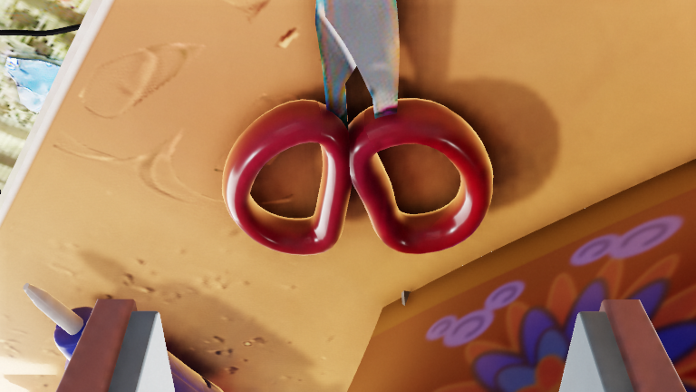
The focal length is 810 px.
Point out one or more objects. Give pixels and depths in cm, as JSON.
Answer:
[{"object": "red handled scissors", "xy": [351, 41], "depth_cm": 17.2}, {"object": "black cord", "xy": [6, 33], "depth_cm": 53.4}]

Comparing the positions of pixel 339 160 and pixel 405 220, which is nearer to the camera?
pixel 339 160

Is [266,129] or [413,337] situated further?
[413,337]

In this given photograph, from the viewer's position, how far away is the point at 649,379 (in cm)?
8.4

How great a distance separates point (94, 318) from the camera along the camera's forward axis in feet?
0.300

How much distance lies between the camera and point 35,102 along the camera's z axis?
1.941ft

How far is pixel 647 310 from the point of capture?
0.182m

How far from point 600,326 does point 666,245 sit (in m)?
0.114

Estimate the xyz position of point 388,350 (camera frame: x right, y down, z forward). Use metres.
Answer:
(0.013, 0.049, 0.257)

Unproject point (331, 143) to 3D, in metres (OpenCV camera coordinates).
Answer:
(-0.004, -0.012, 0.192)

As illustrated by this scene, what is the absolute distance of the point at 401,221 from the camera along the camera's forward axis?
22.7cm

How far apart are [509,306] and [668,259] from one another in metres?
0.049

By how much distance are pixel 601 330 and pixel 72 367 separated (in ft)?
0.190

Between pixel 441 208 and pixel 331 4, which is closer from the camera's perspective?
pixel 331 4

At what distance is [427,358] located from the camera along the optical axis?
236 mm

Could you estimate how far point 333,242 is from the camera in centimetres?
22.7

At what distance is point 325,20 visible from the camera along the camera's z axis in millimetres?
170
